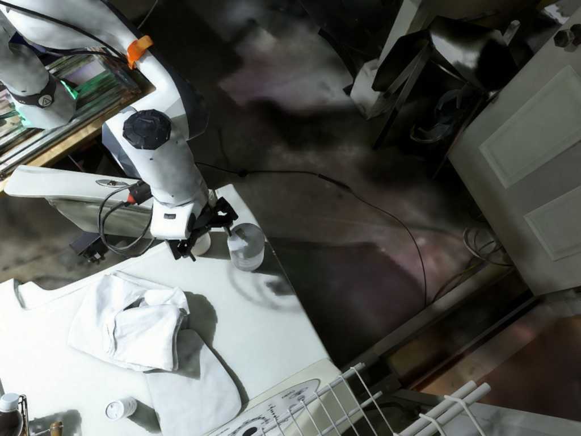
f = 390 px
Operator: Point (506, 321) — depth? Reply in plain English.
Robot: In this image, the depth of point (506, 321) is roughly 175.7 cm.
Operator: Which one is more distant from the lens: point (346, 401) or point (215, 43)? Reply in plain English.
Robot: From the camera's viewpoint, the farther of point (346, 401) and point (215, 43) is point (215, 43).
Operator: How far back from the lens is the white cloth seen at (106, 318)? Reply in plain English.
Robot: The depth of the white cloth seen at (106, 318) is 87.5 cm.
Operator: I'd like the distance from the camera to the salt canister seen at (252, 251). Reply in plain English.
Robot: From the look of it, the salt canister seen at (252, 251) is 88.1 cm from the camera.
